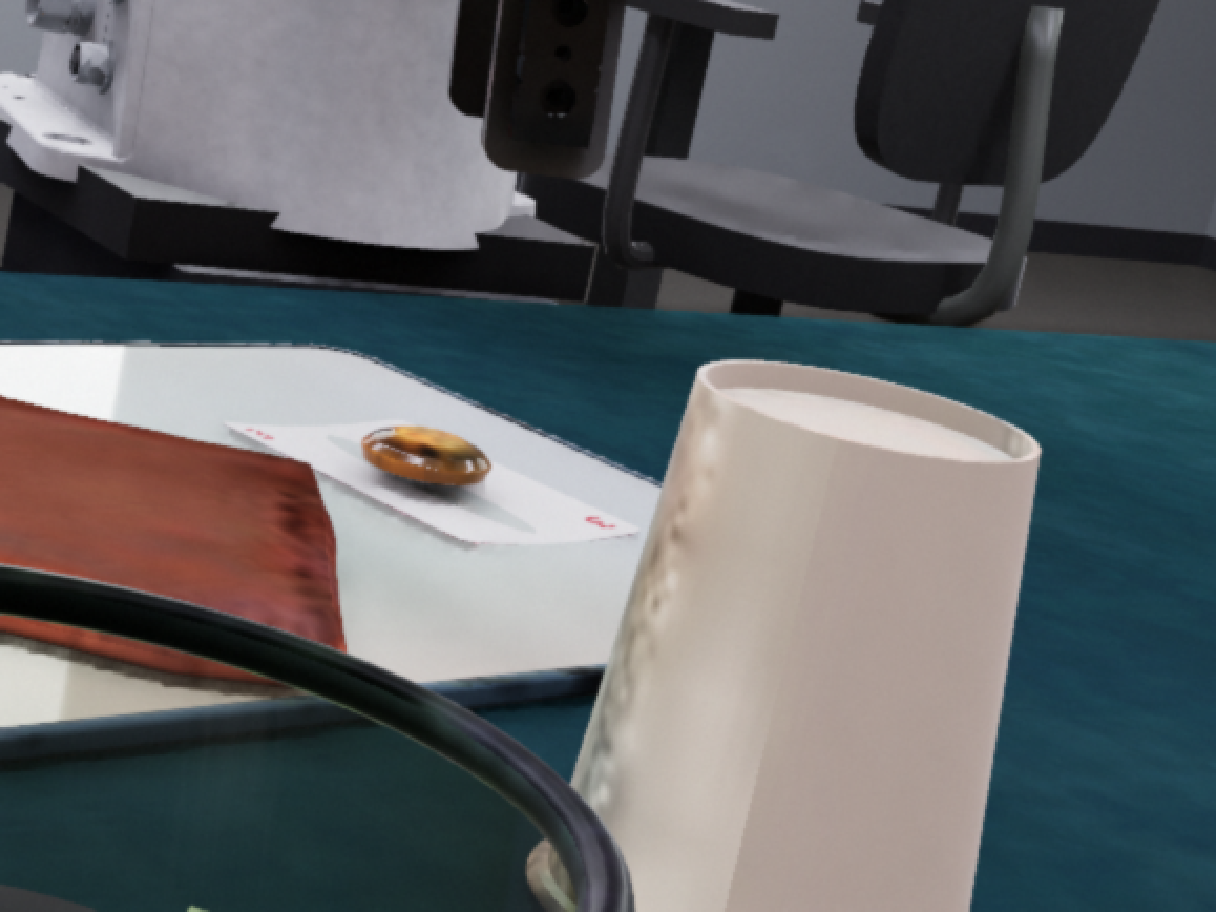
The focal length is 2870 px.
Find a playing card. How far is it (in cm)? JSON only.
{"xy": [532, 501], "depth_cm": 66.6}
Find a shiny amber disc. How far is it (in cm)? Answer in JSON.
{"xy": [439, 452], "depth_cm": 65.0}
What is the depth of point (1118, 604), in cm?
71.7
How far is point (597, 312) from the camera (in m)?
0.958
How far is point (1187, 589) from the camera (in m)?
0.749
